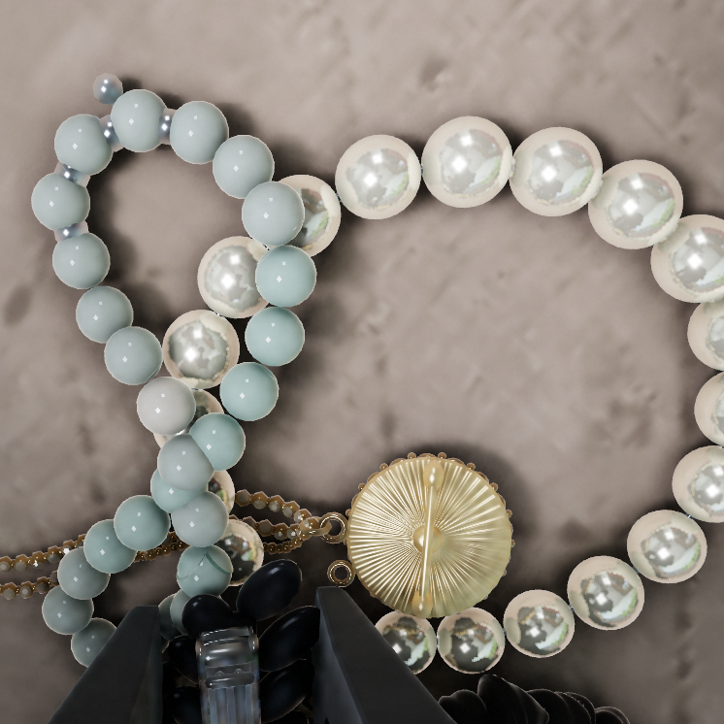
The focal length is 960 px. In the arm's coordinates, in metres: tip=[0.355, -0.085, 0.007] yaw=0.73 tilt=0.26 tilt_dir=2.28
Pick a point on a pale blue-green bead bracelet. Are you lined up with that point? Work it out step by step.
Pale blue-green bead bracelet: pixel (234, 159)
Going straight down, the gripper lands at: (235, 610)
Offset right in the image ≈ 0.000 m
Offset up in the image ≈ 0.055 m
Image right, in the arm's axes = (cos(yaw), sin(yaw)) = (cos(0.73), sin(0.73)) = (0.745, 0.667)
Image up, in the arm's axes = (-sin(yaw), cos(yaw)) = (-0.667, 0.745)
Move = offset right * image right + offset up * image up = 0.000 * (0.745, 0.667) + 0.055 * (-0.667, 0.745) = (-0.037, 0.041) m
Goal = tip + move = (0.355, -0.085) + (-0.037, 0.041) = (0.318, -0.044) m
Distance to move = sqrt((-0.037)^2 + 0.041^2) = 0.055 m
Lined up (within 0.02 m)? 0.055 >= 0.02, so no
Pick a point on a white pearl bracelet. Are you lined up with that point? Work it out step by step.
White pearl bracelet: pixel (543, 167)
Going straight down, the gripper lands at: (235, 610)
Offset right in the image ≈ 0.031 m
Offset up in the image ≈ 0.054 m
Image right, in the arm's axes = (cos(yaw), sin(yaw)) = (cos(0.73), sin(0.73)) = (0.745, 0.667)
Image up, in the arm's axes = (-sin(yaw), cos(yaw)) = (-0.667, 0.745)
Move = offset right * image right + offset up * image up = 0.031 * (0.745, 0.667) + 0.054 * (-0.667, 0.745) = (-0.013, 0.061) m
Goal = tip + move = (0.355, -0.085) + (-0.013, 0.061) = (0.342, -0.024) m
Distance to move = sqrt((-0.013)^2 + 0.061^2) = 0.062 m
Lined up (within 0.02 m)? 0.062 >= 0.02, so no
